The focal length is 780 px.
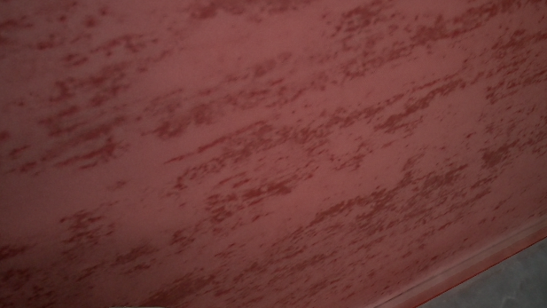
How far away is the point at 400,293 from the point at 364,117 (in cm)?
23.4

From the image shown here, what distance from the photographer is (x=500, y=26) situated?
0.478 m

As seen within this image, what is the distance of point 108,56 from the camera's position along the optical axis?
0.333 metres

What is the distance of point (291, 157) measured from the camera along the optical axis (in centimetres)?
44.7

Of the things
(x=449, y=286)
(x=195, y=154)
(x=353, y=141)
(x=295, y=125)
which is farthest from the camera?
(x=449, y=286)

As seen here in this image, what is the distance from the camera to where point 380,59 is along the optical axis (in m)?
0.434

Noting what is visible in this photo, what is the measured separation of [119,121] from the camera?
36.0 cm

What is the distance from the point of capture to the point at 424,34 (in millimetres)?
441

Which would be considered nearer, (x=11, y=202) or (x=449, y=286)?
(x=11, y=202)

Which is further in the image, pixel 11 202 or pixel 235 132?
pixel 235 132

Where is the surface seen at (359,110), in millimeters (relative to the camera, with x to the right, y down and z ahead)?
(50, -25, 454)

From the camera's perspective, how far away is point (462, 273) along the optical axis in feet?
2.174

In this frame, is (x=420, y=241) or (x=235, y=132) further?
(x=420, y=241)

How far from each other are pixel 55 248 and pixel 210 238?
9.6 centimetres

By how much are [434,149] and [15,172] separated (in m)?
0.288

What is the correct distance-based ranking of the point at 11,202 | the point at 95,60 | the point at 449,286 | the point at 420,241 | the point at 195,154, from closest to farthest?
the point at 95,60, the point at 11,202, the point at 195,154, the point at 420,241, the point at 449,286

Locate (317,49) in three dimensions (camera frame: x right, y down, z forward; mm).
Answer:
(23, -54, 401)

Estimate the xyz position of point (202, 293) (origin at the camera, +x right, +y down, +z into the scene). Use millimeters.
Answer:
(-44, 87, 487)

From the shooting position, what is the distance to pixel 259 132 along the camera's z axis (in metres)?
0.418

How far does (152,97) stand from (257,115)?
6.7cm

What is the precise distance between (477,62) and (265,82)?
164mm

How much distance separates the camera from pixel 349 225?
53.1 centimetres

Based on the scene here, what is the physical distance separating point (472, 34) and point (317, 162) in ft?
0.398
